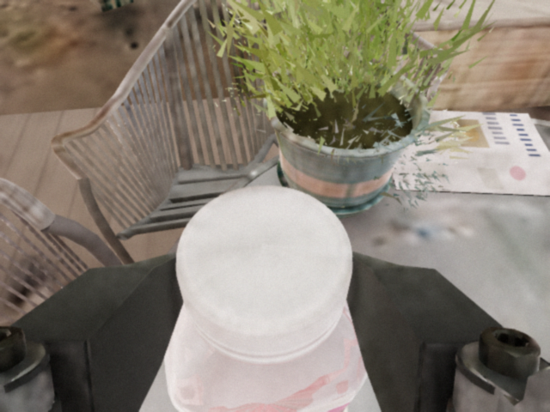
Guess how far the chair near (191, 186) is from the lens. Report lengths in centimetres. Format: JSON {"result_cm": 79.5}
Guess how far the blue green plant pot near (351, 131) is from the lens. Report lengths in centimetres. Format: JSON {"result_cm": 36.0}
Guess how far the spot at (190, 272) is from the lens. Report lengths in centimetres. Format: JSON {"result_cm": 8.2}
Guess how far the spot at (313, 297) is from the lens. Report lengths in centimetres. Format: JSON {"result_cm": 7.9}
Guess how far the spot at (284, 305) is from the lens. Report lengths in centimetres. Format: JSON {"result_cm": 7.7}
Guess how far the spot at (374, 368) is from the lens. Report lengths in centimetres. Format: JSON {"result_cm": 6.6}
